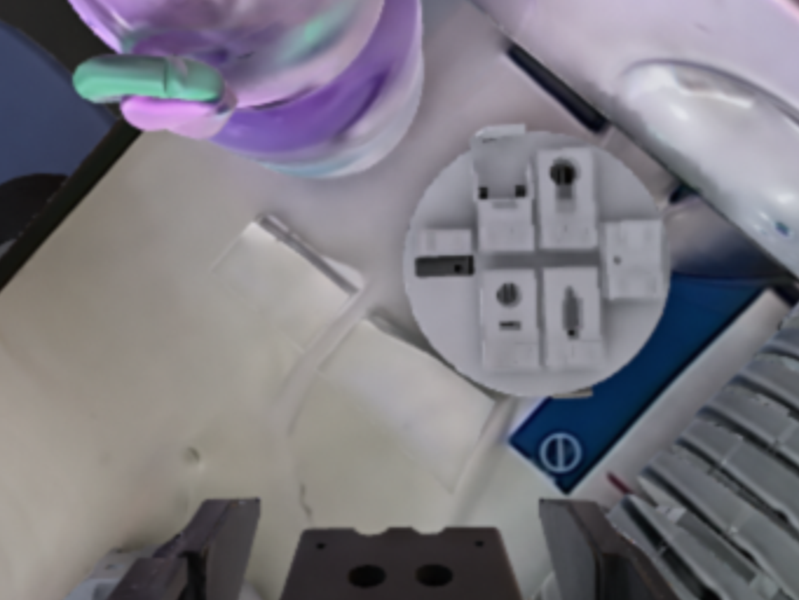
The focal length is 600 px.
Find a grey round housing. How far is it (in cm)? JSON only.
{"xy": [589, 244], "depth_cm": 22.8}
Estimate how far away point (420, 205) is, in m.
0.240
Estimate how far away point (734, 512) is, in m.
0.180
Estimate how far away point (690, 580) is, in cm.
17.8
